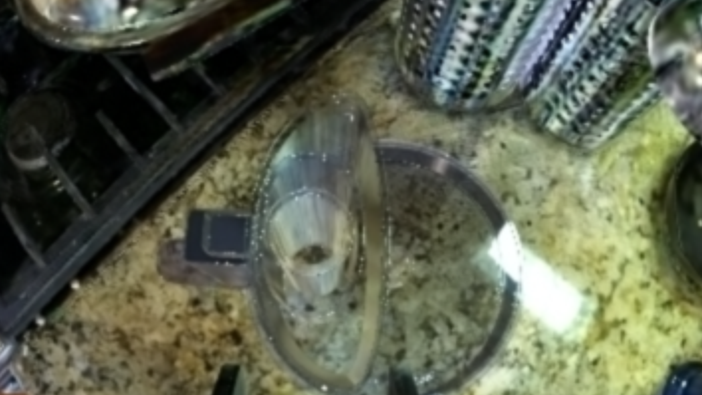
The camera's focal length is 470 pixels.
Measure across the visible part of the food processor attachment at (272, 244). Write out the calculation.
Actual size ≈ 8.8 cm
Endpoints: (202, 244), (390, 244)
Size in the image = 390 - 202 = 188 px
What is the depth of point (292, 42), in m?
0.401
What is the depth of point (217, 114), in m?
0.371
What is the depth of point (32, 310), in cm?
30.4
